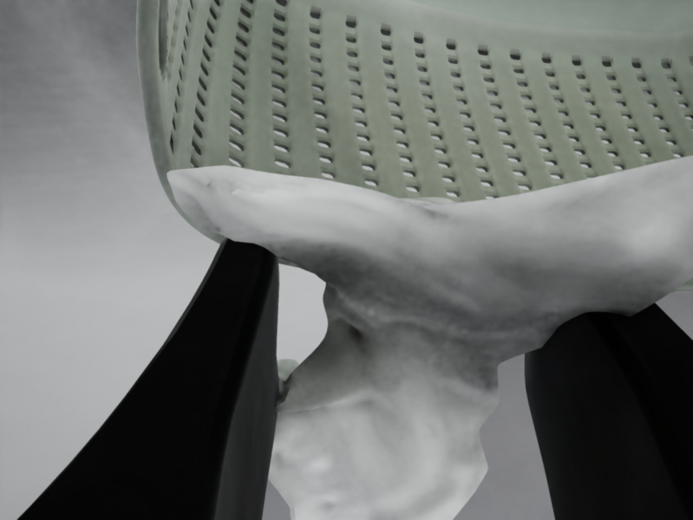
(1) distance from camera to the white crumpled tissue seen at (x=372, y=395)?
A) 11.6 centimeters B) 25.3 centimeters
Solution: A) 11.6 centimeters
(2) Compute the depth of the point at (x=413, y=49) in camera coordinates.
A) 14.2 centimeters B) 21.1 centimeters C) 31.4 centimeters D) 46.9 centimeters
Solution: B) 21.1 centimeters
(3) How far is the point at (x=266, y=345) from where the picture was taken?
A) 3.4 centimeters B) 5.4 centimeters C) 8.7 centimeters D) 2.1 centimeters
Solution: C) 8.7 centimeters
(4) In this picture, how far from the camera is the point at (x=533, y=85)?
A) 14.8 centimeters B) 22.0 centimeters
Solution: B) 22.0 centimeters
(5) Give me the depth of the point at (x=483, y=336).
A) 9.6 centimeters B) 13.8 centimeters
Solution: A) 9.6 centimeters
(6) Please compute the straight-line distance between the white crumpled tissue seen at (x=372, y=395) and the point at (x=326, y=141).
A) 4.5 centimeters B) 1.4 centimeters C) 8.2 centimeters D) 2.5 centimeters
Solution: C) 8.2 centimeters
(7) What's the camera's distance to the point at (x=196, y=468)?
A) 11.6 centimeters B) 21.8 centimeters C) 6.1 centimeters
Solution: C) 6.1 centimeters
